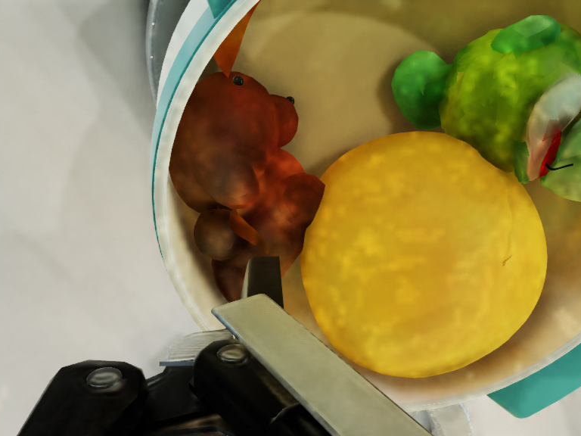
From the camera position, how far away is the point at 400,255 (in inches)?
7.20

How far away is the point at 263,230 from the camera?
20.1cm

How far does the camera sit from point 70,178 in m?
0.251

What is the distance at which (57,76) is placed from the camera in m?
0.236

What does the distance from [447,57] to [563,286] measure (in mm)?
70

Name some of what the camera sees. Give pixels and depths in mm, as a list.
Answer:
- yellow toy food (399, 257): 183 mm
- green plush toy (516, 82): 191 mm

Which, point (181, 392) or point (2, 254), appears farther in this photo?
point (2, 254)

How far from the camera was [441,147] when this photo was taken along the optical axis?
0.198 meters

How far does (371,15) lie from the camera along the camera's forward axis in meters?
0.216

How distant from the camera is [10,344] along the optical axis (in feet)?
0.899

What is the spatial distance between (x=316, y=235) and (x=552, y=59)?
69mm

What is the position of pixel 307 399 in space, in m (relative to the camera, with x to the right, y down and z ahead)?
(0.002, 0.021, 0.093)

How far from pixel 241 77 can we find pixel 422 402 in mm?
95

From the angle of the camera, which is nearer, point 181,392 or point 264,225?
point 181,392

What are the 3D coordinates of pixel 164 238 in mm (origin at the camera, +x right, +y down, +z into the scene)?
(-27, 4, 169)

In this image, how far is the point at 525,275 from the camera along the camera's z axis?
7.47 inches

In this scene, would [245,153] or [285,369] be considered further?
[245,153]
